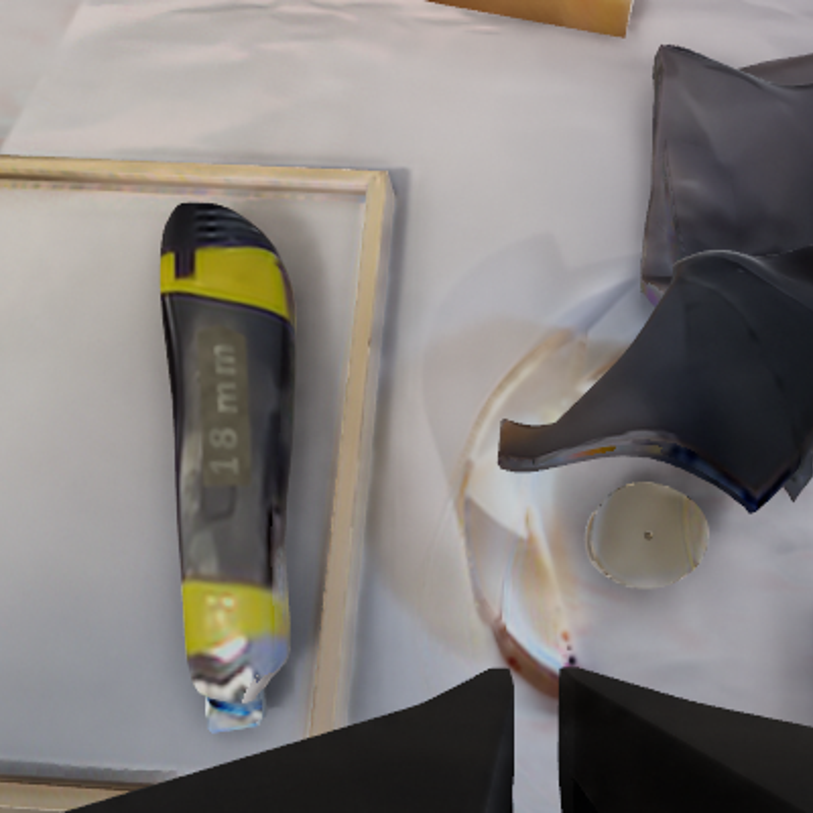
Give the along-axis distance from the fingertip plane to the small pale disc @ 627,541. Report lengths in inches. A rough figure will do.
4 inches in the pointing direction.
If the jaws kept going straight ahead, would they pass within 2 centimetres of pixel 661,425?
No.
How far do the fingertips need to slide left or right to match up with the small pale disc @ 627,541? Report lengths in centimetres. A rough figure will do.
Should be 3 centimetres right.
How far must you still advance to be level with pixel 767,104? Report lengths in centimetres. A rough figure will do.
16 centimetres in the pointing direction.
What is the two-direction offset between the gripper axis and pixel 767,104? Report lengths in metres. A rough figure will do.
It's 0.09 metres right and 0.14 metres up.
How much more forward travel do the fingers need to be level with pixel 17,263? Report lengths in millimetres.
151 millimetres ahead.
